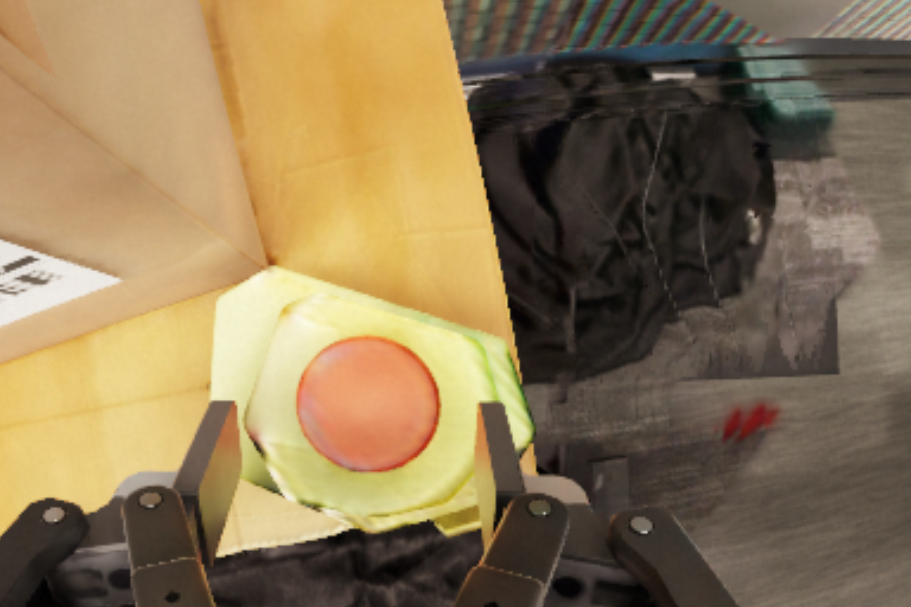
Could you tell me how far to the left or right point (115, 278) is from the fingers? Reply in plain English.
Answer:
3 inches to the left to line up with point (115, 278).
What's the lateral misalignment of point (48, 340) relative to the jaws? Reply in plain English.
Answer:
Should be 6 inches to the left.
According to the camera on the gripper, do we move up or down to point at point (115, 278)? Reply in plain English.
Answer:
Go up.
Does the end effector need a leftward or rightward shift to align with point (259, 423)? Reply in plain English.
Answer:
Left, that's it.
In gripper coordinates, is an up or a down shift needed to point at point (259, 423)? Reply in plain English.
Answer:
In gripper coordinates, the vertical direction toward point (259, 423) is down.
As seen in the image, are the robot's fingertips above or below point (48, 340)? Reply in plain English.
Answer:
The robot's fingertips appear below point (48, 340) in the image.
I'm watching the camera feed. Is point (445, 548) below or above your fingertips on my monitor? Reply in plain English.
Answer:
Point (445, 548) appears below the fingertips in the image.
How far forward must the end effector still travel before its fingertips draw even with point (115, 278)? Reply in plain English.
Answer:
Point (115, 278): 2 inches.
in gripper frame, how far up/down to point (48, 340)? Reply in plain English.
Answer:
The up/down offset of point (48, 340) from the tool axis, in the gripper frame, is 1 inch down.
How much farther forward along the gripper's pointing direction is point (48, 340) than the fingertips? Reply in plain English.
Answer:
Around 4 inches forward.
